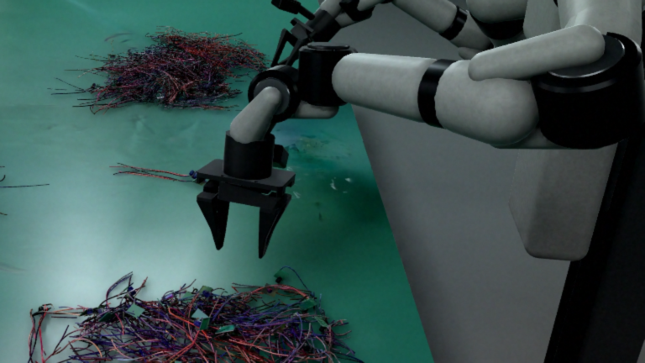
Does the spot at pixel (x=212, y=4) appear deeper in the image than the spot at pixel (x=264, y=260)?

Yes.

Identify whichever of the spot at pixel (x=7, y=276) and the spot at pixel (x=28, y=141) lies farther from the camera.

The spot at pixel (x=28, y=141).

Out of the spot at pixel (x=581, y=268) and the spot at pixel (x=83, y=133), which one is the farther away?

The spot at pixel (x=83, y=133).

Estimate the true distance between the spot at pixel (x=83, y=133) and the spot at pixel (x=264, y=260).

~58 centimetres.

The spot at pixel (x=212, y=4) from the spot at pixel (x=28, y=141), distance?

~120 centimetres.

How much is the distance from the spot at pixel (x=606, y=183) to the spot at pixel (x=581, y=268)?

~19 centimetres.

